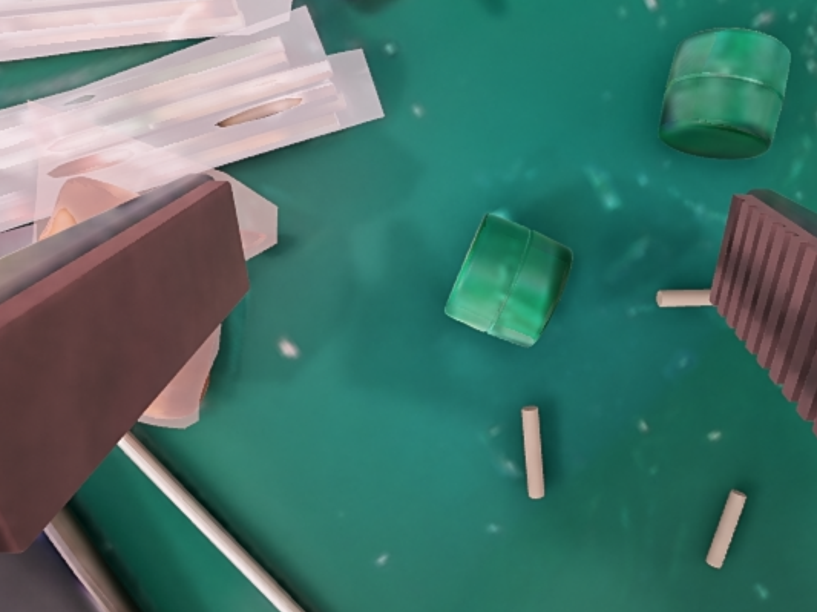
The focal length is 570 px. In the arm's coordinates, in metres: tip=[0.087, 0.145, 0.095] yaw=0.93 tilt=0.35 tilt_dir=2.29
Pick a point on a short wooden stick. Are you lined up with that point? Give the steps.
Short wooden stick: pixel (532, 451)
Going straight down, the gripper lands at: (464, 225)
Error right in the image ≈ 0.022 m
Error up in the image ≈ -0.072 m
Image right, in the arm's axes = (cos(yaw), sin(yaw)) = (cos(0.93), sin(0.93)) = (0.598, 0.802)
Image up, in the arm's axes = (-sin(yaw), cos(yaw)) = (-0.802, 0.598)
Move = error right × image right + error up × image up = 0.022 × (0.598, 0.802) + (-0.072) × (-0.802, 0.598) = (0.071, -0.025) m
New position = tip + move = (0.087, 0.145) + (0.071, -0.025) = (0.158, 0.120) m
Length of the move = √(0.071² + (-0.025)²) = 0.075 m
Lined up (within 0.02 m)? 0.075 ≥ 0.02, so no
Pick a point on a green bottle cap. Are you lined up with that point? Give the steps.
Green bottle cap: pixel (724, 109)
Going straight down, the gripper lands at: (464, 225)
Error right in the image ≈ 0.065 m
Error up in the image ≈ 0.031 m
Image right, in the arm's axes = (cos(yaw), sin(yaw)) = (cos(0.93), sin(0.93)) = (0.598, 0.802)
Image up, in the arm's axes = (-sin(yaw), cos(yaw)) = (-0.802, 0.598)
Move = error right × image right + error up × image up = 0.065 × (0.598, 0.802) + 0.031 × (-0.802, 0.598) = (0.014, 0.071) m
New position = tip + move = (0.087, 0.145) + (0.014, 0.071) = (0.101, 0.216) m
Length of the move = √(0.014² + 0.071²) = 0.072 m
Lined up (within 0.02 m)? 0.072 ≥ 0.02, so no
